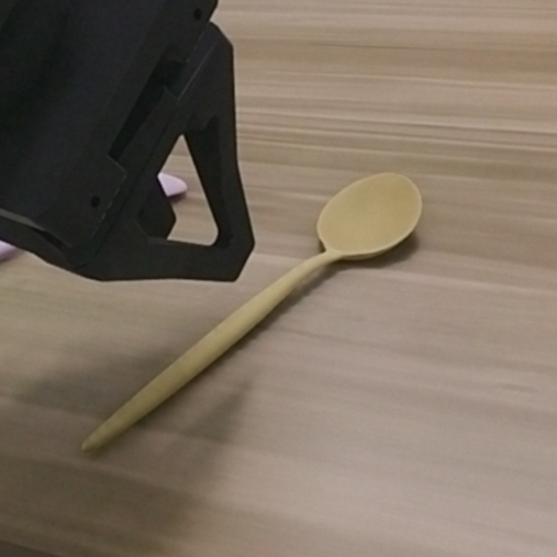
Next, the distance between the yellow spoon at x=371, y=208 and the spot at x=271, y=419.
0.125 meters
How much distance separates the camera from the yellow spoon at x=371, y=208?
0.388 meters
Which has the larger depth value, the spot at x=366, y=222 or the spot at x=227, y=49?
the spot at x=366, y=222
Quick one: the spot at x=152, y=327 nearer the lens than the spot at x=178, y=153?
yes
